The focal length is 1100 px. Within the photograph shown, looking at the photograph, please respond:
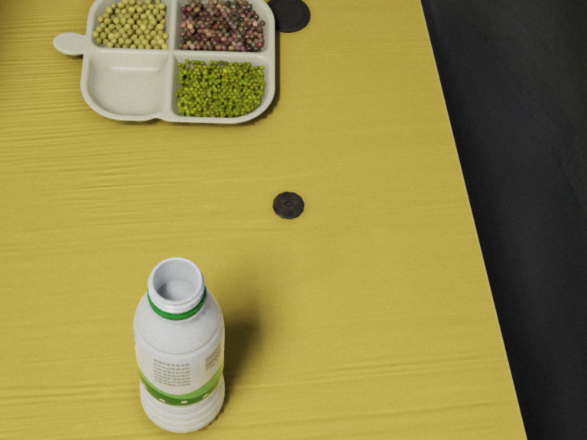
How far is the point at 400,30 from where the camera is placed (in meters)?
1.048

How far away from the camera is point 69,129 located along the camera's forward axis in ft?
3.165

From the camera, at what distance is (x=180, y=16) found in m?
1.024

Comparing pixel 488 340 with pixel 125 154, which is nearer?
pixel 488 340

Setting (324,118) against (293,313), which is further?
(324,118)

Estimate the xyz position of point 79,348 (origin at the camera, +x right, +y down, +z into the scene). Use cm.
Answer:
(-16.6, 10.0, 85.8)

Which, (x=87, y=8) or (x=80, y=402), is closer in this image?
(x=80, y=402)

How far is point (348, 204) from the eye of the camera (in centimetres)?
94.3

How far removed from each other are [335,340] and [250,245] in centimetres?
10.9

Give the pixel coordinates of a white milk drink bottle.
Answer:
(181, 332)

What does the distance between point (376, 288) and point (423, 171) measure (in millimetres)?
126

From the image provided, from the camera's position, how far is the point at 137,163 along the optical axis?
95.1 centimetres

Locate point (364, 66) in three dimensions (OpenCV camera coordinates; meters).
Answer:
(0.066, -0.143, 1.023)

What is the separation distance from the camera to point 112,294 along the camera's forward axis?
2.900 feet

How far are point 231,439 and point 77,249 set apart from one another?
0.207m

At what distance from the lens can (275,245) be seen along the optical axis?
3.008ft

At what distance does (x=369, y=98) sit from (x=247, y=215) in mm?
169
